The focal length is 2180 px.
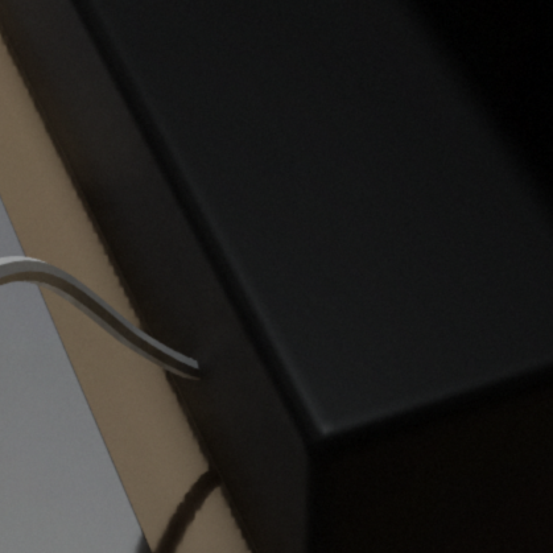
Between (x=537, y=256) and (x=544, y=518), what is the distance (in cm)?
6.6

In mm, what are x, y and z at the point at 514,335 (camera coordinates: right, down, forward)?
(54, 14, 498)

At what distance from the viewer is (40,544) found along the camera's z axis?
557 mm

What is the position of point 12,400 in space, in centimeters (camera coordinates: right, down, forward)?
(-7.2, 3.4, 58.9)

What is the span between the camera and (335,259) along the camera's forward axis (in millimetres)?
514

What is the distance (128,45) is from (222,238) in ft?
0.24

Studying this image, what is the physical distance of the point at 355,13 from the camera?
57.4cm

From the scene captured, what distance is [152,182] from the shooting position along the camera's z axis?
55.3cm

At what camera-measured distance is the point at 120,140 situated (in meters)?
0.57

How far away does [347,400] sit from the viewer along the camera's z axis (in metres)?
0.48

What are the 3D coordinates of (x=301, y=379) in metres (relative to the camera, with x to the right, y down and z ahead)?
(0.006, 0.023, 0.489)

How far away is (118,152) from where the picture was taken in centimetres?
58.3

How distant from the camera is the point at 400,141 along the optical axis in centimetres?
54.1

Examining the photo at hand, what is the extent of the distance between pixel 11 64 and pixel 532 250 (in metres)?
0.24

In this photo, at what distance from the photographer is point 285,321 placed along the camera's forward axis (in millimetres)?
501
